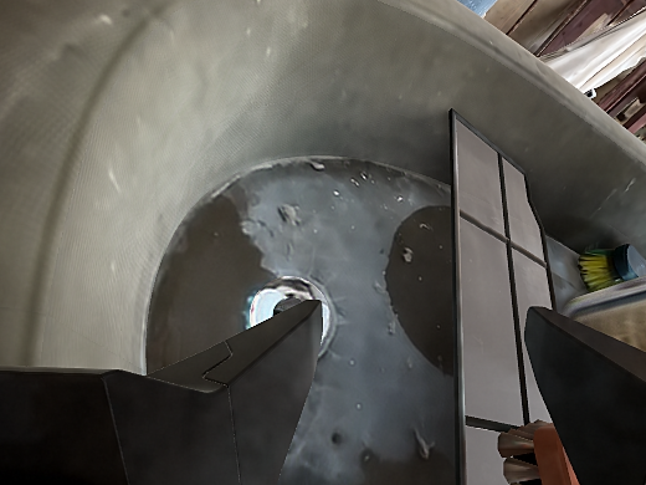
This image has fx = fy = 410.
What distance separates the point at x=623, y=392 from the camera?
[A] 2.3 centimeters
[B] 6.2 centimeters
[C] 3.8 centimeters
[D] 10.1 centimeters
[B]
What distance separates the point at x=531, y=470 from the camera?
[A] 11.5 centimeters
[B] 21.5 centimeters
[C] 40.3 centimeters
[B]
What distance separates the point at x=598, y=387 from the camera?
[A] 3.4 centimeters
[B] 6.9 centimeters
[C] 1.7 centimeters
[B]
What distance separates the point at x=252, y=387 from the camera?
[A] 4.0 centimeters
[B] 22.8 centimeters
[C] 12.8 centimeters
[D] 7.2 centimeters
[D]
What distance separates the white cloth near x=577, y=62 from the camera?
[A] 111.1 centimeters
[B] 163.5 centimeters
[A]
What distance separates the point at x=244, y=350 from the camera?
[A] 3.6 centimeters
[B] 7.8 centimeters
[B]
